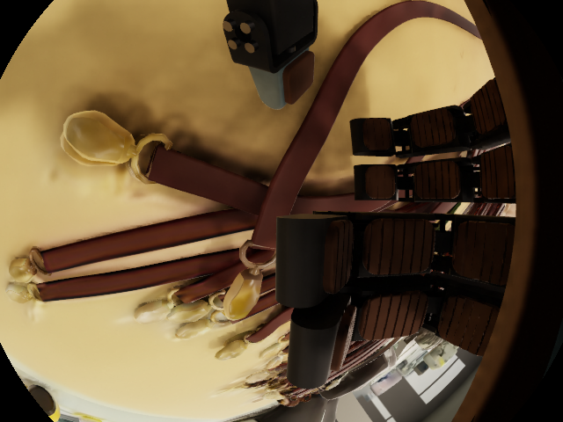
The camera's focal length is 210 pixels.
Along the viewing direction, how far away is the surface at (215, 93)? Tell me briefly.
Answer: Looks like 8.8 cm.
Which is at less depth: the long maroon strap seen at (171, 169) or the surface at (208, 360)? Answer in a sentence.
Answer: That would be the long maroon strap seen at (171, 169).
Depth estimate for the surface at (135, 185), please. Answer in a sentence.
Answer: The depth is 9.1 cm.
